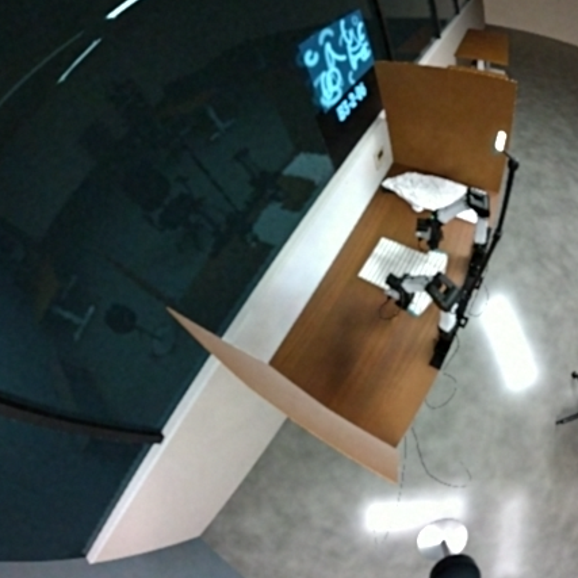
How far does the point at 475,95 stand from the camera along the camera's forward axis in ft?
3.34

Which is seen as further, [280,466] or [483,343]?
[280,466]

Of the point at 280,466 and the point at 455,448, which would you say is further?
the point at 280,466

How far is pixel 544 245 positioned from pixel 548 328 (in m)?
0.76

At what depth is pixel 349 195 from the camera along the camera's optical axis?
5.114ft

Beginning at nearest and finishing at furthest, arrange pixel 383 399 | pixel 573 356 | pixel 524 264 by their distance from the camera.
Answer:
pixel 383 399
pixel 573 356
pixel 524 264

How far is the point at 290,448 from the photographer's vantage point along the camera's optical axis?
1954 millimetres

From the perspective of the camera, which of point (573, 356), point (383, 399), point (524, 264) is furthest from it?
point (524, 264)

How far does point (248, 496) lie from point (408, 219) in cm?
229.5

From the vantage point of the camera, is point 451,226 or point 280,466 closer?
point 451,226

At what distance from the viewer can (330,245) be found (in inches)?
62.90

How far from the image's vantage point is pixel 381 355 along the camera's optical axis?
133.7 centimetres

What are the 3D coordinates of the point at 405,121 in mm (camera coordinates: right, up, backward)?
(713, 1024, -1478)

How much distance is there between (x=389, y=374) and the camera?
1.28 meters

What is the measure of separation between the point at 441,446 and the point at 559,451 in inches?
37.30

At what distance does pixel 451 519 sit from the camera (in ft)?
4.24

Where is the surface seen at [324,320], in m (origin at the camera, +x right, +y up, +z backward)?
(0.187, -0.166, -1.534)

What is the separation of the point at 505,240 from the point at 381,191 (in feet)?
4.25

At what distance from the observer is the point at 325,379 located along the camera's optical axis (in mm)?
1385

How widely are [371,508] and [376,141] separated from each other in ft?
7.91

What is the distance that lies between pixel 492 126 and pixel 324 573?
3.04 meters

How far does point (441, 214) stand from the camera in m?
1.16

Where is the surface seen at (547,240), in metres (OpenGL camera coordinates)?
(2.275, 0.417, -1.824)
